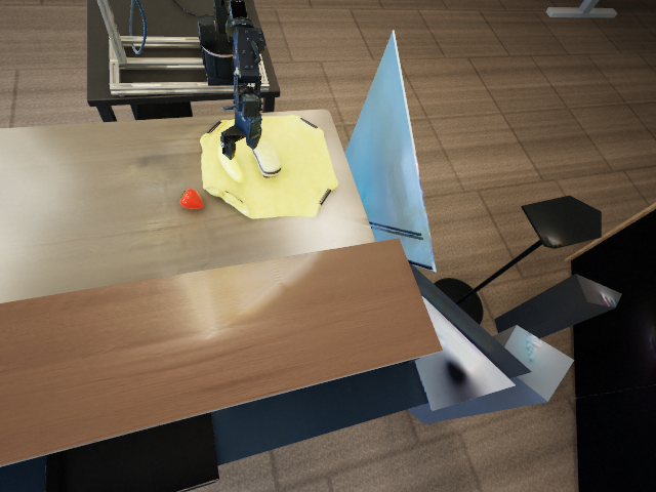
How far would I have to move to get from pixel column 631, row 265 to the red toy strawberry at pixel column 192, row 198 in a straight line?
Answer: Approximately 1.58 metres
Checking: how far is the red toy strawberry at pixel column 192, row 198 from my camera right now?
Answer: Approximately 0.78 metres
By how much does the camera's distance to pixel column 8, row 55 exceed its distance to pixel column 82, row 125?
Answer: Approximately 1.01 metres
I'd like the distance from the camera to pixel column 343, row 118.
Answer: Approximately 2.06 metres
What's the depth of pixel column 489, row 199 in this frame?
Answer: Approximately 1.97 metres
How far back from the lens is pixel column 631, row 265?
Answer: Approximately 1.46 metres
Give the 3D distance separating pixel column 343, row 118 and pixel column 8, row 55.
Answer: Approximately 1.65 metres
